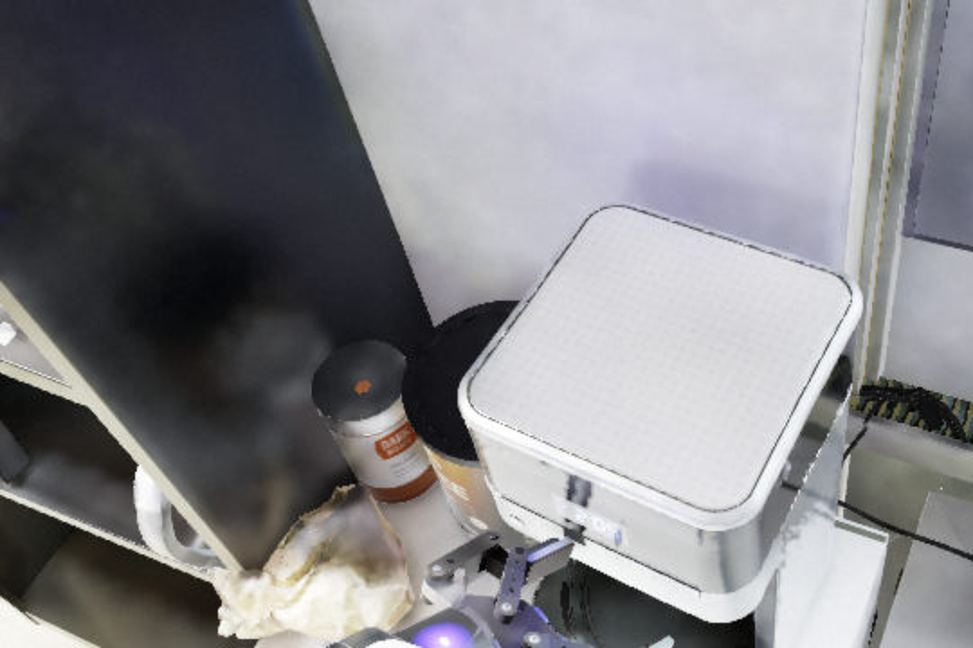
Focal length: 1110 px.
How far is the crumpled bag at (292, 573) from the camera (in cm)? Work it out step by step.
Actual size ≈ 16.2 cm
Edge pixels: (215, 590), (403, 550)
Size in the image = √((403 − 215)² + (590 − 550)²) = 192 px
Distance from the camera = focal length × actual size / size in the image = 1110 × 16.2 / 192 = 93.7 cm
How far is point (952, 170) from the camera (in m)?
0.826
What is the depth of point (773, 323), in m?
0.677
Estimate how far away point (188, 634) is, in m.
1.856
